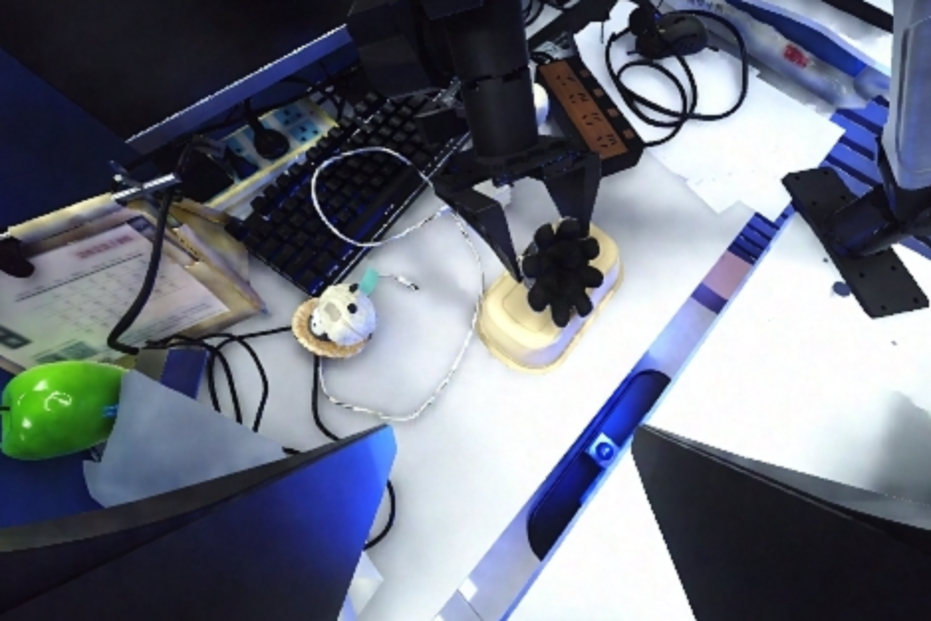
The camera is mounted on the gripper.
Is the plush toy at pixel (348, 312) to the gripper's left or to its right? Left
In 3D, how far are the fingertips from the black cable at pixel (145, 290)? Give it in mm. About 346 mm
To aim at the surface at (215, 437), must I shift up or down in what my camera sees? Down
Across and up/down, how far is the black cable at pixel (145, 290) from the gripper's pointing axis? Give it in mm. Left by 295 mm and down by 50 mm
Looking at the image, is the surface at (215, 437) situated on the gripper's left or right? Left
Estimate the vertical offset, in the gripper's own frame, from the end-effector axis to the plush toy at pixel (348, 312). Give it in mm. Down by 91 mm
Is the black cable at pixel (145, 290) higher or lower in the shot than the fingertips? Higher
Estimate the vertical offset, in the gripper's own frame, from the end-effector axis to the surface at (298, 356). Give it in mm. Down by 156 mm
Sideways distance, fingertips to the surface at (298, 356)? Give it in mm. Left by 225 mm
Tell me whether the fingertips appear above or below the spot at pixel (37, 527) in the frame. Above
